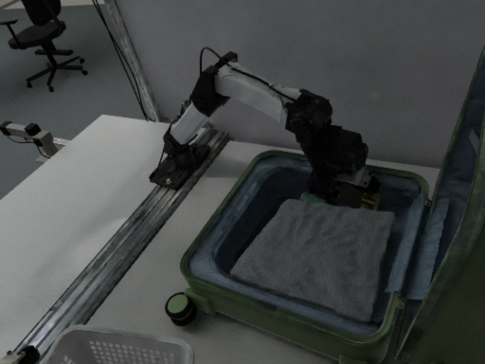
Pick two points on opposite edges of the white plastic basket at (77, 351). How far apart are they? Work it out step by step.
Real size ≈ 24.9 cm
Edges: (53, 344), (189, 344)
Size in pixels = 189 - 53 = 136 px
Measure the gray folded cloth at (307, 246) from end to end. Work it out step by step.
Real size ≈ 24.2 cm
Edges: (260, 232), (381, 268)
Size in pixels = sqrt((381 - 260)^2 + (268 - 232)^2) = 126 px
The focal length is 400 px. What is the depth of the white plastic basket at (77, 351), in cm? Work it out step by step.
Distance = focal length * real size / size in pixels = 400 * 24.9 / 136 = 73.2 cm
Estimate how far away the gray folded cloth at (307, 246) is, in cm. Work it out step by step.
Distance = focal length * real size / size in pixels = 400 * 24.2 / 126 = 76.8 cm
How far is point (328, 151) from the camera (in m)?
0.768
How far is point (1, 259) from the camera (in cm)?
107.3
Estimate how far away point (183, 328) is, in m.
0.827
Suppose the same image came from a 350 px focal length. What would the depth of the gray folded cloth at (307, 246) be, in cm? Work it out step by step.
Distance = focal length * real size / size in pixels = 350 * 24.2 / 126 = 67.2 cm
